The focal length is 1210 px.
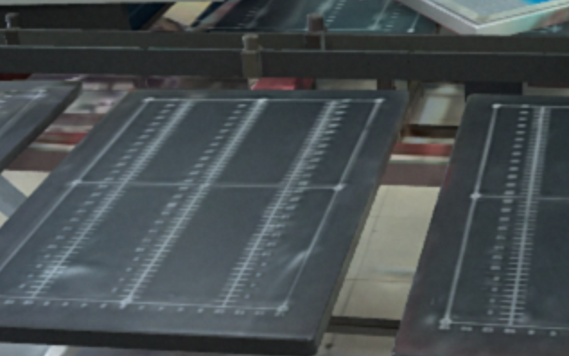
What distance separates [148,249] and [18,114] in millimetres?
456

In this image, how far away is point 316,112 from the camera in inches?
62.66

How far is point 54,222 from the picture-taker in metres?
1.39

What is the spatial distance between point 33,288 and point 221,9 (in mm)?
854

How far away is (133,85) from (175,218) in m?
2.12

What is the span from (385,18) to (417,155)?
393 mm

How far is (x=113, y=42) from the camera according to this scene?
1.86 meters

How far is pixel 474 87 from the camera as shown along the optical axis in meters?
2.73

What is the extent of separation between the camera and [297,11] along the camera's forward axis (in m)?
1.97

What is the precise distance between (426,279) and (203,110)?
533 mm

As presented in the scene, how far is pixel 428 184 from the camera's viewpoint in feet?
5.16

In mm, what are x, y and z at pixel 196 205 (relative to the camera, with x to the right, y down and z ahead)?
(-99, 31, 1386)

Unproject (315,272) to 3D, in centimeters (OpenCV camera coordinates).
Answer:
(3.1, 9.5, 122.8)

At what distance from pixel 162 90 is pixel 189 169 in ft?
0.89

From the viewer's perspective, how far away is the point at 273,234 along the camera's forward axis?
1307mm

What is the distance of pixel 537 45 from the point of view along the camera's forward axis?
5.553ft

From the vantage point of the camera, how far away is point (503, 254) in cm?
123.2

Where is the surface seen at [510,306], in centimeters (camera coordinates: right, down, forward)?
(21.4, 12.2, 114.6)
